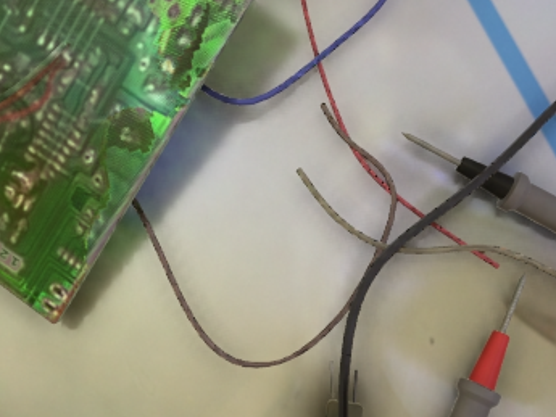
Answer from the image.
Prompt: Can you measure the point at (331, 414) to the point at (440, 229), in centimeters?
Response: about 7.0 cm

Prompt: depth from camera for the point at (152, 28)
I need it in centimeters.
Response: about 15.0 cm

Prompt: How far is the point at (113, 113) from where the picture was taken, in centimeters?
Response: about 15.3 cm

Prompt: What distance is the point at (440, 229) from the camera at, in centimeters?
Response: about 17.2 cm

Prompt: depth of the point at (331, 414)
I need it in centimeters.
Response: about 16.0 cm

Prompt: Looking at this photo, what's the depth of the point at (65, 305), in centimeters?
Response: about 16.0 cm

